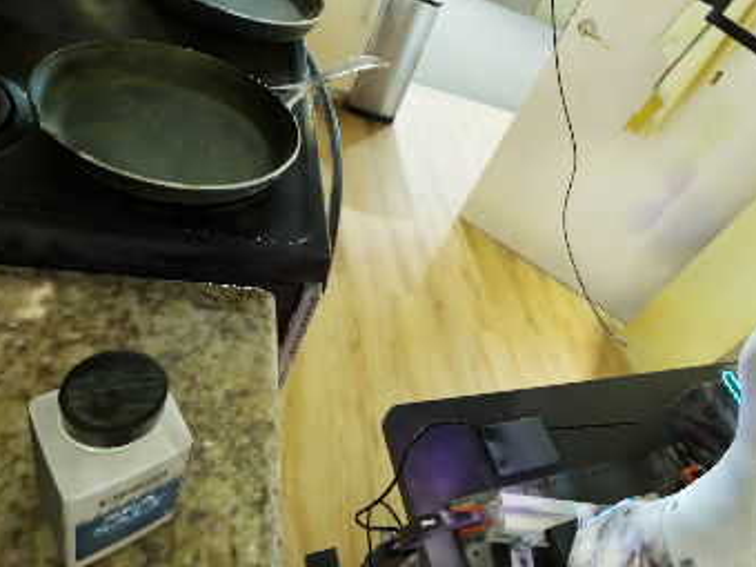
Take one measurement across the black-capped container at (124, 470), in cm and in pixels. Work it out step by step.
Actual size ≈ 10.2 cm
Edges: (35, 482), (188, 463)
Size in the image = √((188 - 35)² + (482 - 463)²) = 154 px
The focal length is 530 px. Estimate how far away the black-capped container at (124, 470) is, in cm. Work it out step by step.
Depth = focal length × actual size / size in the image = 530 × 10.2 / 154 = 35.1 cm
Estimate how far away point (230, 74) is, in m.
0.715
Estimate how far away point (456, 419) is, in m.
0.735
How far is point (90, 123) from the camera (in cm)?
58.6
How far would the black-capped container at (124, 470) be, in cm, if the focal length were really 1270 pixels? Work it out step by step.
Depth = focal length × actual size / size in the image = 1270 × 10.2 / 154 = 84.1 cm
